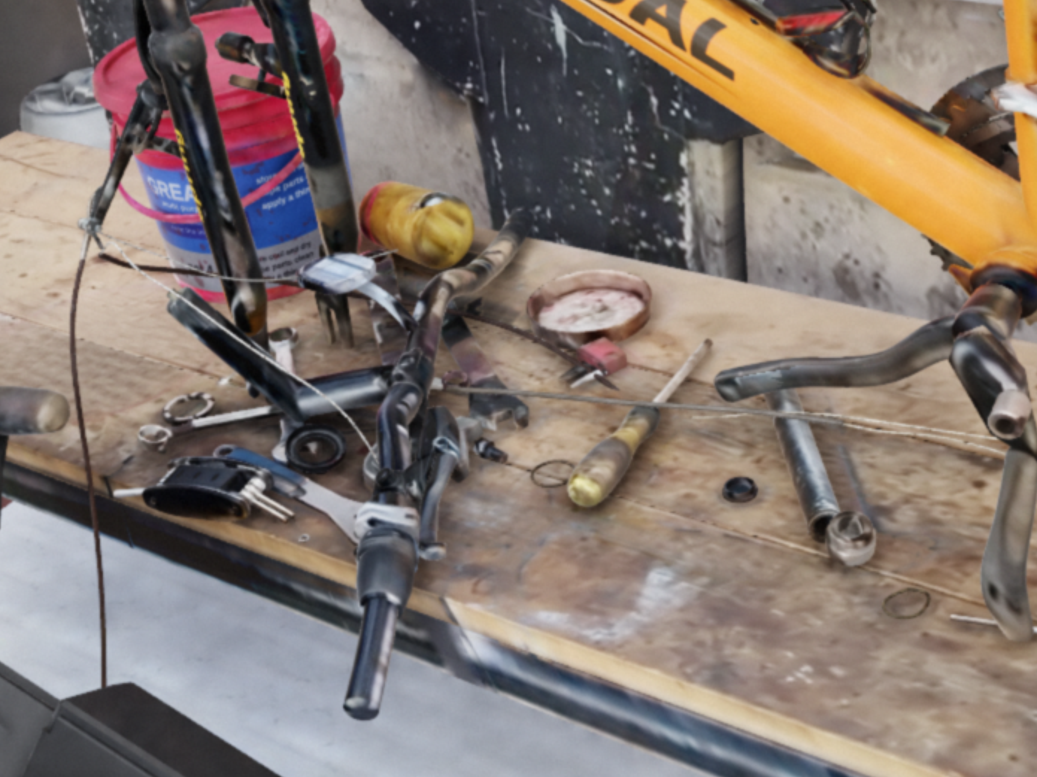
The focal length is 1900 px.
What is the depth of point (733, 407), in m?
1.337
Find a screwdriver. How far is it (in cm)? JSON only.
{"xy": [17, 418], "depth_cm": 130.2}
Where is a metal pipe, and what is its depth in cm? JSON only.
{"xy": [855, 545], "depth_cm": 119.0}
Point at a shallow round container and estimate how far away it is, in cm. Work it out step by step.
Position in the image: (564, 319)
Edge pixels: (528, 315), (650, 301)
Size in pixels = √((650 − 528)² + (315 − 301)²) = 123 px
Physical size ≈ 9.9 cm
Distance from the camera = focal length × physical size ÷ size in pixels = 1900 × 9.9 ÷ 123 = 152.9 cm
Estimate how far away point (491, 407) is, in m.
1.420
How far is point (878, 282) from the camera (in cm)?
159.8
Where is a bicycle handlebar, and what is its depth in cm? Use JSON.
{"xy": [385, 555], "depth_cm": 123.0}
